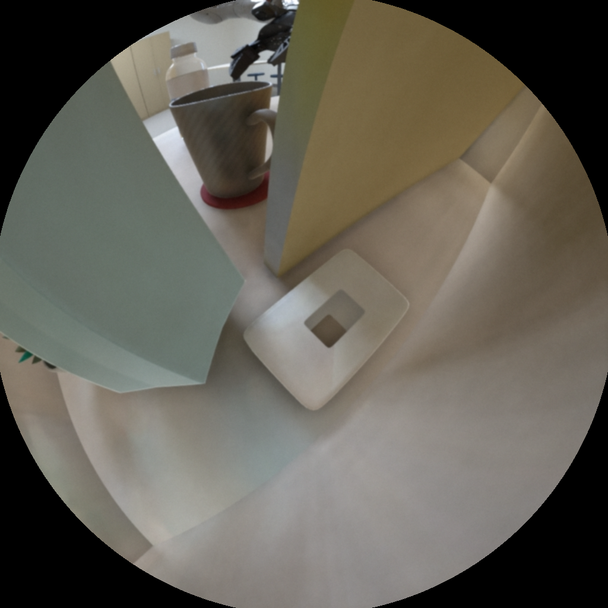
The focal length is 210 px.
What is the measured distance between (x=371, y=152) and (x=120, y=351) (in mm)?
125

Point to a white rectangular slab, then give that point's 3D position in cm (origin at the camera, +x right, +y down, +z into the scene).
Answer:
[292, 345], at (-0.5, 2.0, 10.0)

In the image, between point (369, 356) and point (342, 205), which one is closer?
point (369, 356)

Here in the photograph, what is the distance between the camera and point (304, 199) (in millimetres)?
82

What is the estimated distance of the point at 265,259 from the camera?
5.84 inches

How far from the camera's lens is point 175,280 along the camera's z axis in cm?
6.0

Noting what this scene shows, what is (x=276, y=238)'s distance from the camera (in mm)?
112

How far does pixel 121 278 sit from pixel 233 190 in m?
0.17

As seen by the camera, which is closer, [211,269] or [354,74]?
[354,74]

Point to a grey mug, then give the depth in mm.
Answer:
(220,138), 120 mm

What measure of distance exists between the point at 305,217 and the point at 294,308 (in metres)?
0.05

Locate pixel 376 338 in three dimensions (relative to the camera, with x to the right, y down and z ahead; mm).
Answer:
(37, 17, 104)

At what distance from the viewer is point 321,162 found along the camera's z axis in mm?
65

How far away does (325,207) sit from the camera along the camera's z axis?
106mm

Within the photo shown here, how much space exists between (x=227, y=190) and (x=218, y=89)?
115 mm

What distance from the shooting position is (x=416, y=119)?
7.0 cm

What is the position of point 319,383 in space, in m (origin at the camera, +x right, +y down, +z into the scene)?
(0.007, 0.036, 0.094)

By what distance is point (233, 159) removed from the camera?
0.14m
